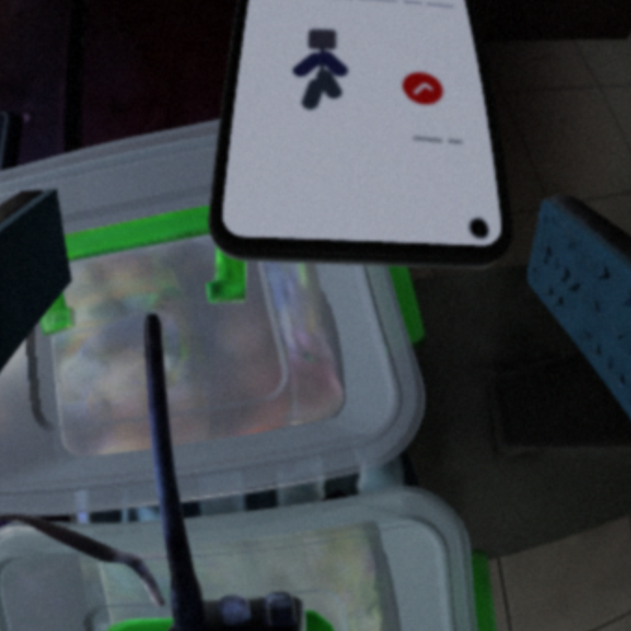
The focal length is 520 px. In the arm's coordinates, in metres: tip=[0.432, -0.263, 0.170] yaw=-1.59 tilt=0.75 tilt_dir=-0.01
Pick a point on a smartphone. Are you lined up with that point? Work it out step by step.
Smartphone: pixel (334, 36)
Spot straight below the gripper: (300, 349)
Error right in the picture ≈ 0.010 m
Error up in the picture ≈ 0.069 m
Picture right, in the arm's axes = (cos(yaw), sin(yaw)) = (cos(-1.59), sin(-1.59)) = (-0.019, -1.000)
Picture up, in the arm's axes = (-sin(yaw), cos(yaw)) = (1.000, -0.019)
Move = error right * picture right + error up * picture up = 0.010 * (-0.019, -1.000) + 0.069 * (1.000, -0.019) = (0.069, -0.011) m
Goal = tip + move = (0.432, -0.263) + (0.069, -0.011) = (0.501, -0.274) m
Length of the move = sqrt(0.069^2 + (-0.011)^2) = 0.070 m
Lined up (within 0.02 m)? 0.070 >= 0.02, so no
